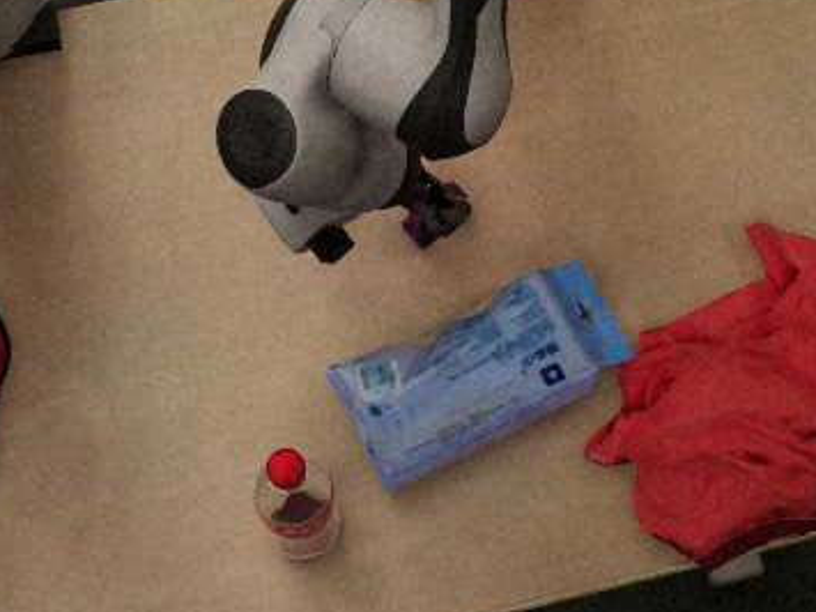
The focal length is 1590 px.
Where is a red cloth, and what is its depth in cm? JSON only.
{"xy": [741, 429], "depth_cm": 139.6}
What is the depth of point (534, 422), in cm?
146.6
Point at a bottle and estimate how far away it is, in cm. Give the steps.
Position in the image: (290, 528)
Edge pixels: (257, 514), (335, 498)
Apparent size = sqrt((335 - 257)^2 + (514 - 498)^2) = 80 px
Physical size: about 6.3 cm
Depth = focal length * physical size / apparent size = 1590 * 6.3 / 80 = 125.2 cm
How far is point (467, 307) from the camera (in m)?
1.508
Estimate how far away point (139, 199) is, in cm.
154.8
